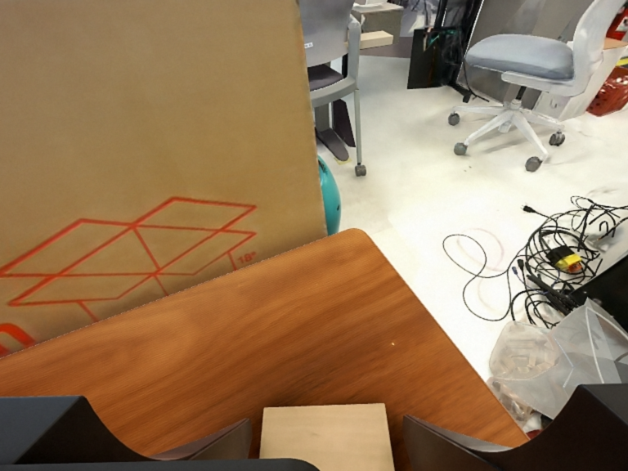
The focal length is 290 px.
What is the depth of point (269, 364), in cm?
16.9
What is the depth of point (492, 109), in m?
1.639
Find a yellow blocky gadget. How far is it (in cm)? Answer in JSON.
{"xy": [572, 260], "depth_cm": 107.1}
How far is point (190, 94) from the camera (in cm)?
15.7
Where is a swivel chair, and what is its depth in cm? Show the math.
Position in the image: (545, 62)
Opposite edges: (469, 49), (582, 93)
Size in the image = √((582 − 469)² + (93 − 49)²) = 121 px
Actual size ≈ 52.1 cm
Depth = focal length × actual size ÷ size in the image = 290 × 52.1 ÷ 121 = 124.9 cm
